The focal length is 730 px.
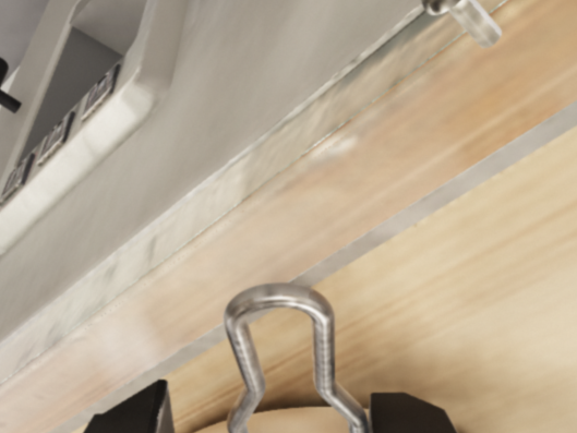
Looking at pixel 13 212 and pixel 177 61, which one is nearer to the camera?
pixel 177 61

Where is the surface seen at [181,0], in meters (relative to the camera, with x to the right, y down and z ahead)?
(-0.040, -0.082, 0.279)

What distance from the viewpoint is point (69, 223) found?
0.248 meters

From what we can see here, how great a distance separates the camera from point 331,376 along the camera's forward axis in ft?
0.313

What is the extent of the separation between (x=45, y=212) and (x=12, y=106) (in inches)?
7.30

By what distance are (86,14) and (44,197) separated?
0.153 meters

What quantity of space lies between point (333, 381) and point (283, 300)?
2.0 centimetres

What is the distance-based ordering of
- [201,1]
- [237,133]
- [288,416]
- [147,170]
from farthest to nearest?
[201,1] > [147,170] > [237,133] > [288,416]

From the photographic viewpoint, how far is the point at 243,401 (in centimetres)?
10.1

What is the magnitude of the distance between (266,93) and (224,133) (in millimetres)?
16

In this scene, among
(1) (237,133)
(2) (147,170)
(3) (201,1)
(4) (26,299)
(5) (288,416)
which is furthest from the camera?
(3) (201,1)

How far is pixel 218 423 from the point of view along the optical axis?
15.5cm

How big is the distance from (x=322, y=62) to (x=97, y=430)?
99 millimetres

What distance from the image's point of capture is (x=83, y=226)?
0.771 feet

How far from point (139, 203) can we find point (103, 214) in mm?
24

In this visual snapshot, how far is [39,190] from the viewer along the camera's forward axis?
0.270m

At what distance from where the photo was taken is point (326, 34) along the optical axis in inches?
6.90

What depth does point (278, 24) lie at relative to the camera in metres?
0.201

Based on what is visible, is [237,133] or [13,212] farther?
[13,212]

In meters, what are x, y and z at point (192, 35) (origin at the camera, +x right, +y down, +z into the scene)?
(-0.033, -0.063, 0.255)

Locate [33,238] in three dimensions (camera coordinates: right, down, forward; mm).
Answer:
(-95, 8, 271)

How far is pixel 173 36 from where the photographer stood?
26.2 cm

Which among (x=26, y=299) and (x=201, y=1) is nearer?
(x=26, y=299)
